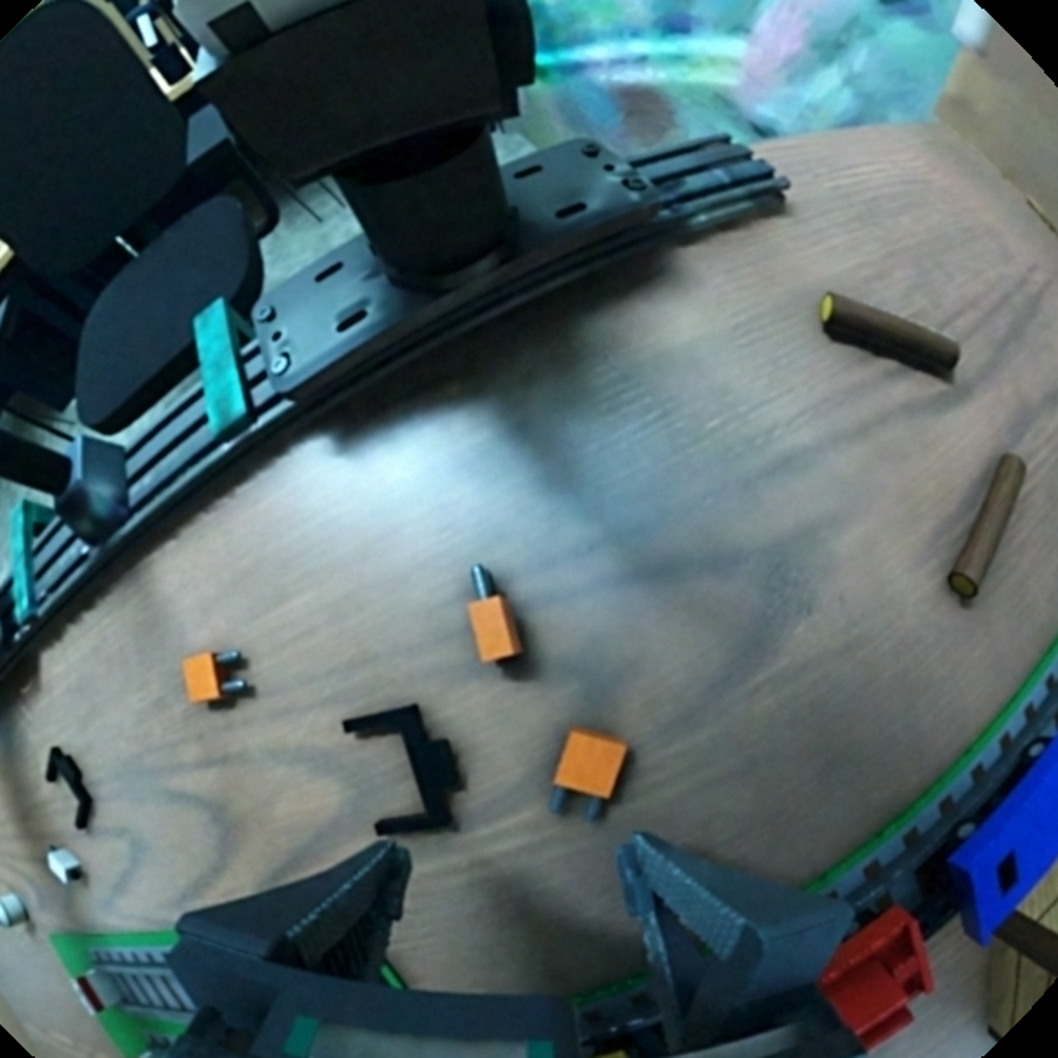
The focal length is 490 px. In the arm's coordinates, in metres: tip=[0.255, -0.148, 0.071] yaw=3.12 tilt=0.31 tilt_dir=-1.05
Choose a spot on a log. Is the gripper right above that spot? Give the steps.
Log: pixel (1008, 470)
Where the gripper would land: (533, 805)
Offset right in the picture ~ 0.248 m
Offset up in the picture ~ 0.133 m
Picture right, in the arm's axes = (cos(yaw), sin(yaw)) = (cos(3.12), sin(3.12)) = (-1.000, 0.022)
Picture up, in the arm's axes = (-sin(yaw), cos(yaw)) = (-0.022, -1.000)
Move = offset right * picture right + offset up * picture up = 0.248 * (-1.000, 0.022) + 0.133 * (-0.022, -1.000) = (-0.251, -0.128) m
New position = tip + move = (0.255, -0.148) + (-0.251, -0.128) = (0.004, -0.276) m
Length of the move = sqrt((-0.251)**2 + (-0.128)**2) = 0.282 m
Lined up (within 0.02 m)? 0.282 >= 0.02, so no
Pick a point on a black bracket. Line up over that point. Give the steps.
Black bracket: pixel (435, 767)
Where the gripper would land: (533, 805)
Offset right in the picture ~ -0.038 m
Offset up in the picture ~ 0.017 m
Picture right, in the arm's axes = (cos(yaw), sin(yaw)) = (cos(3.12), sin(3.12)) = (-1.000, 0.022)
Picture up, in the arm's axes = (-sin(yaw), cos(yaw)) = (-0.022, -1.000)
Move = offset right * picture right + offset up * picture up = -0.038 * (-1.000, 0.022) + 0.017 * (-0.022, -1.000) = (0.038, -0.018) m
New position = tip + move = (0.255, -0.148) + (0.038, -0.018) = (0.293, -0.166) m
Length of the move = sqrt(0.038**2 + (-0.018)**2) = 0.042 m
Already lined up (within 0.02 m)? 0.042 >= 0.02, so no
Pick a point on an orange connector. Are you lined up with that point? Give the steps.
Orange connector: pixel (496, 641)
Where the gripper would land: (533, 805)
Offset right in the picture ~ -0.011 m
Offset up in the picture ~ 0.070 m
Picture right, in the arm's axes = (cos(yaw), sin(yaw)) = (cos(3.12), sin(3.12)) = (-1.000, 0.022)
Picture up, in the arm's axes = (-sin(yaw), cos(yaw)) = (-0.022, -1.000)
Move = offset right * picture right + offset up * picture up = -0.011 * (-1.000, 0.022) + 0.070 * (-0.022, -1.000) = (0.009, -0.070) m
New position = tip + move = (0.255, -0.148) + (0.009, -0.070) = (0.264, -0.218) m
Length of the move = sqrt(0.009**2 + (-0.070)**2) = 0.071 m
Lined up (within 0.02 m)? 0.071 >= 0.02, so no
